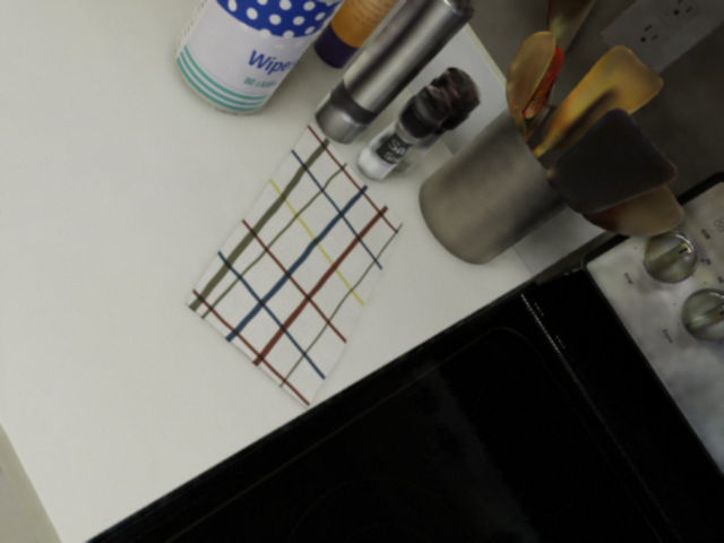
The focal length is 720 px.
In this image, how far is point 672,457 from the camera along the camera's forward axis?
2.619 feet

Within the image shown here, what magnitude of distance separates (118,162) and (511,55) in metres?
0.501

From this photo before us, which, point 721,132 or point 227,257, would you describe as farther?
point 721,132

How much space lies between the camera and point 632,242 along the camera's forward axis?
719mm

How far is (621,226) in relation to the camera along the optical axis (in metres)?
0.694

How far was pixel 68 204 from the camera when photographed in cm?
56.9

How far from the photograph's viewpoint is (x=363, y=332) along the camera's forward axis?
0.690m

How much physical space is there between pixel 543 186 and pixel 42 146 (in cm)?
47.0

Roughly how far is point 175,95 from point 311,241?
193mm

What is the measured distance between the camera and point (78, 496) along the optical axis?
0.469m

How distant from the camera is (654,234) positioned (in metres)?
0.685

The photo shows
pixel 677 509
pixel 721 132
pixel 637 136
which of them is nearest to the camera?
pixel 637 136

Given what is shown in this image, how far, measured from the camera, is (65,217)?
0.561m

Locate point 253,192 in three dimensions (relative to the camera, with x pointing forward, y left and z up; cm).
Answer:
(69.4, 10.4, 7.6)

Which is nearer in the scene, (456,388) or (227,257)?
(227,257)

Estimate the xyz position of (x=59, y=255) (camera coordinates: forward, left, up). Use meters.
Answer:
(0.543, 0.229, 0.012)

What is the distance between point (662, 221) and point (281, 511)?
434mm
